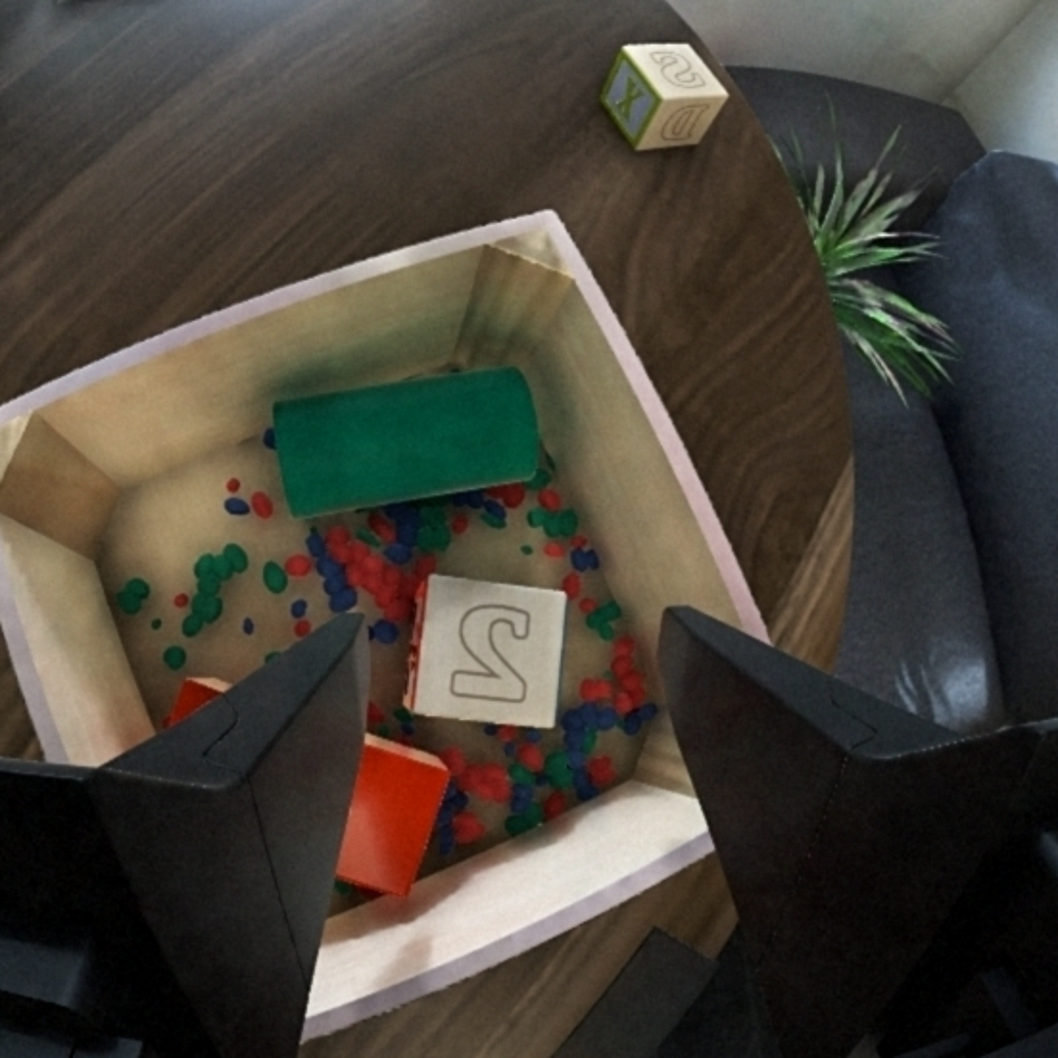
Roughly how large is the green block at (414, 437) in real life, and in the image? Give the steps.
Real size ≈ 5.9 cm
Edge pixels: (278, 461), (537, 417)
Apparent size = √((537 − 278)² + (461 − 417)²) = 263 px
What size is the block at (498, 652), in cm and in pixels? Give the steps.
Real size ≈ 3.5 cm
Edge pixels: (409, 642), (562, 660)
Apparent size = √((562 − 409)² + (660 − 642)²) = 154 px
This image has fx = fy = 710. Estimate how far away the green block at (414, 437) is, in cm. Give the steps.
Depth = focal length × real size ÷ apparent size = 710 × 5.9 ÷ 263 = 15.9 cm
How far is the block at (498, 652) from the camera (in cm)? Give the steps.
Depth = focal length × real size ÷ apparent size = 710 × 3.5 ÷ 154 = 16.1 cm
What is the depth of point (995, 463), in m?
0.901
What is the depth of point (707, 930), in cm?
17.7
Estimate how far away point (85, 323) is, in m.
0.182
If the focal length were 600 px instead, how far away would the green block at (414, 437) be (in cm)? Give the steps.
Depth = focal length × real size ÷ apparent size = 600 × 5.9 ÷ 263 = 13.5 cm
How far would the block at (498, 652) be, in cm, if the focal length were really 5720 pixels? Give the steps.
Depth = focal length × real size ÷ apparent size = 5720 × 3.5 ÷ 154 = 130.0 cm
